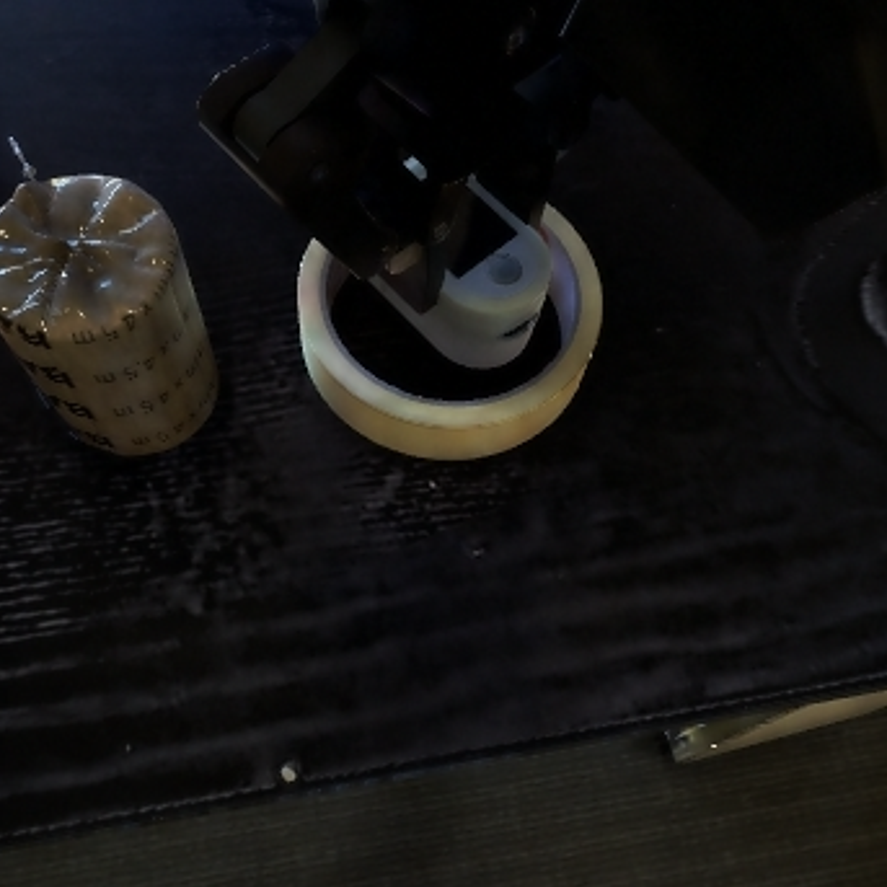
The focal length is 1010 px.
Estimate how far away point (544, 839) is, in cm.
95.5
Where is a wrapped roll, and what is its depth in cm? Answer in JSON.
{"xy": [115, 319], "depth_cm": 24.3}
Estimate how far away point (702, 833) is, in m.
0.963
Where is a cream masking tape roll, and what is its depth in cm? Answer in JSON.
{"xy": [316, 280], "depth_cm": 31.0}
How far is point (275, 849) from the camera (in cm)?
94.1
